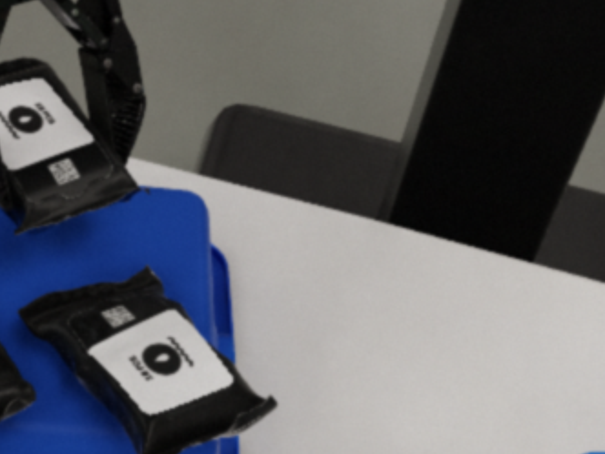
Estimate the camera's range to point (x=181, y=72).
~235.9cm
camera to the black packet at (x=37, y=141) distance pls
~90.5cm
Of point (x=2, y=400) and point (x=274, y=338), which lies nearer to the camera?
point (x=2, y=400)
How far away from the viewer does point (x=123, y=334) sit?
~87.0cm
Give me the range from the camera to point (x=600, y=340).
~108.7cm
